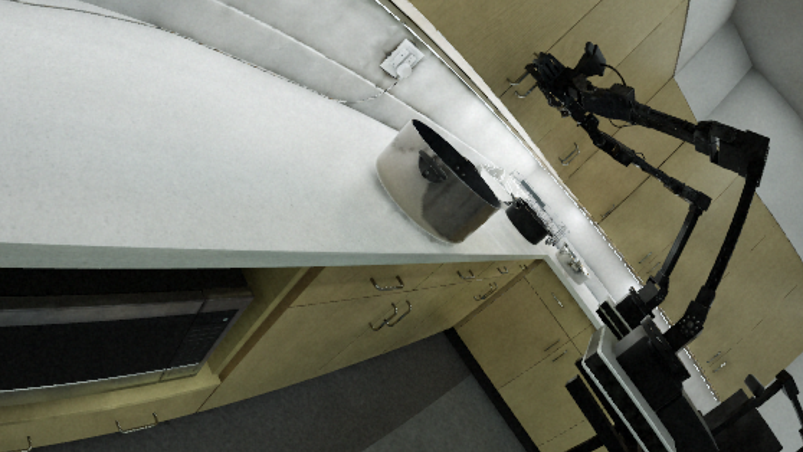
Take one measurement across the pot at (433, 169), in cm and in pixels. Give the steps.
True size ≈ 28.2 cm
Opposite edges: (391, 141), (478, 228)
Size in pixels = √((478 − 391)² + (228 − 141)²) = 123 px
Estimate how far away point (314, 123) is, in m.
0.821
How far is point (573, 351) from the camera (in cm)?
192.4
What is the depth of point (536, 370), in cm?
202.8
